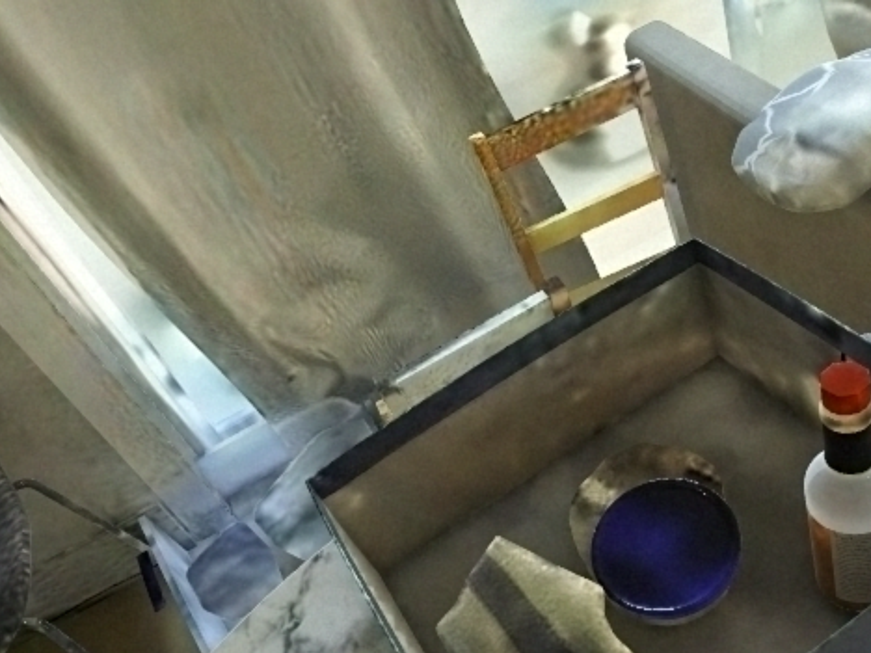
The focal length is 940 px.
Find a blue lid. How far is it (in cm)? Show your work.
Location: (685, 553)
Edges: (592, 548), (742, 548)
Span in the image = 742 − 592 = 150 px
Physical span ≈ 8.6 cm
Depth = focal length × physical span ÷ span in the image = 940 × 8.6 ÷ 150 = 53.9 cm
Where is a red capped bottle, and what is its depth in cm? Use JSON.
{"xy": [851, 529], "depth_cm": 48.0}
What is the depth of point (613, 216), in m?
1.477
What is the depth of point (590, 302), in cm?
62.4
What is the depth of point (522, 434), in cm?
66.1
